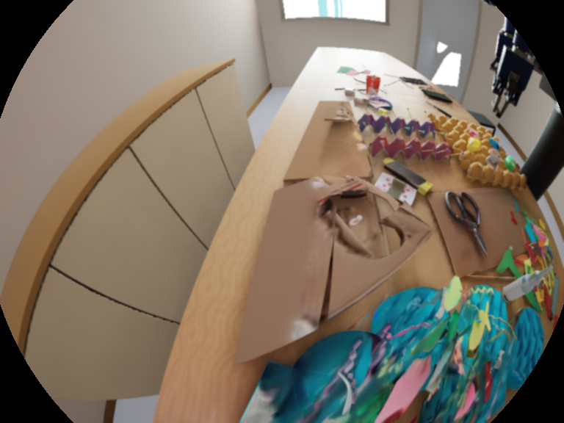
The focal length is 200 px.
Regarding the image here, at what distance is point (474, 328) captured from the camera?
0.417 ft

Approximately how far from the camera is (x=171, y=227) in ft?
2.308

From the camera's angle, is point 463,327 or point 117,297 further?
point 117,297

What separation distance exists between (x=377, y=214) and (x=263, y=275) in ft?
0.738

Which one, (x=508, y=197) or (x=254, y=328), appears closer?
(x=254, y=328)

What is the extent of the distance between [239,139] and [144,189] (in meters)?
0.733

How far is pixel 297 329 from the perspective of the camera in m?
0.200

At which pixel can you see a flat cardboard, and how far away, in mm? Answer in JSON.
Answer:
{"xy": [333, 126], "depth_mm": 511}

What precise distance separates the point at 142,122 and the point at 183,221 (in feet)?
1.430

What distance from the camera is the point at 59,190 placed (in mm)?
377

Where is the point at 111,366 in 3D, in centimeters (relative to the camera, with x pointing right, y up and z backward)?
(-55.9, -50.6, -35.9)

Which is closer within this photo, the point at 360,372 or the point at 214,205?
the point at 360,372

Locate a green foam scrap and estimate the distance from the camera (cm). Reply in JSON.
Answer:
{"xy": [503, 264], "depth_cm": 22.0}

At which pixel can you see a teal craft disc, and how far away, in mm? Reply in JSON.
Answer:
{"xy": [409, 317], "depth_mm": 223}

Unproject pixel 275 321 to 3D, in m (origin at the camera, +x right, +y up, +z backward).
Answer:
(-0.007, -0.126, -0.213)

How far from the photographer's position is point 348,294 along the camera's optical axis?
0.214 metres

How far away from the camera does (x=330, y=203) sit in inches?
12.66

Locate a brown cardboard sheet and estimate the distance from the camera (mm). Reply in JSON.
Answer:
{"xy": [496, 209], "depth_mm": 290}

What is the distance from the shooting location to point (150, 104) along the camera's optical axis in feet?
1.984

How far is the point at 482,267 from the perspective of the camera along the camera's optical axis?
23.5 cm

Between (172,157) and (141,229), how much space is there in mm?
284
